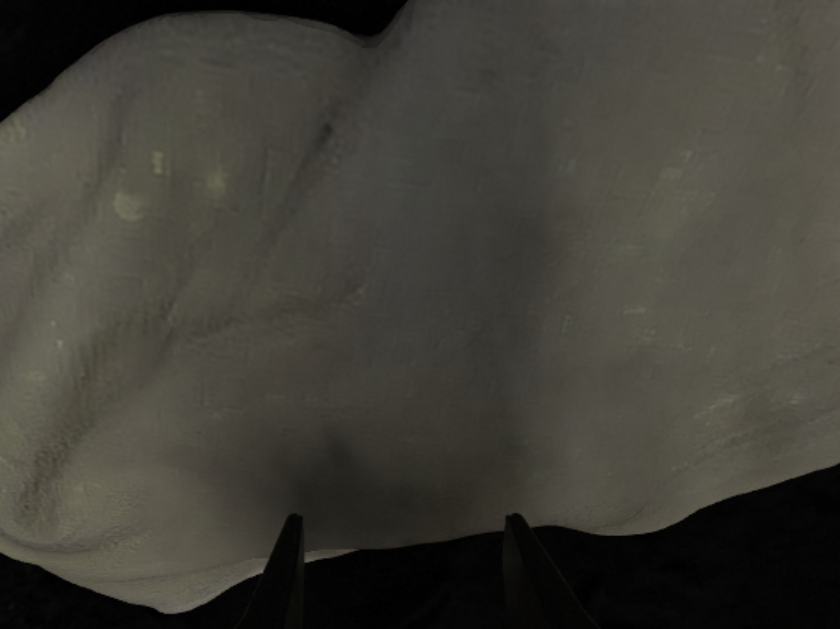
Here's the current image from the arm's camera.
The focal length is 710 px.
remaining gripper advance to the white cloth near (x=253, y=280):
3.3 cm.
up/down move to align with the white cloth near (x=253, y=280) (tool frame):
4.3 cm up.
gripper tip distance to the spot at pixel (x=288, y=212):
7.0 cm.
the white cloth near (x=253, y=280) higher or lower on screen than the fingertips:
Higher.
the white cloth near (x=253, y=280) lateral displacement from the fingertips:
3.2 cm to the left.
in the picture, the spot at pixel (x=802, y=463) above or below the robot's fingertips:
Above.
